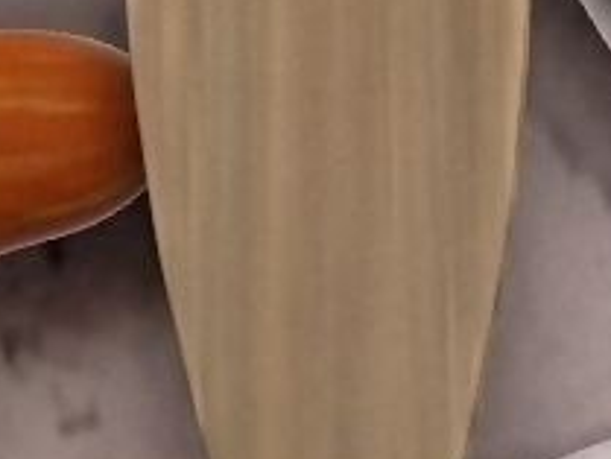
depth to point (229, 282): 13.9 cm
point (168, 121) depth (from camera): 14.0 cm
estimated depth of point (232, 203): 13.9 cm
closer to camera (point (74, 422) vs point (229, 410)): Point (229, 410)
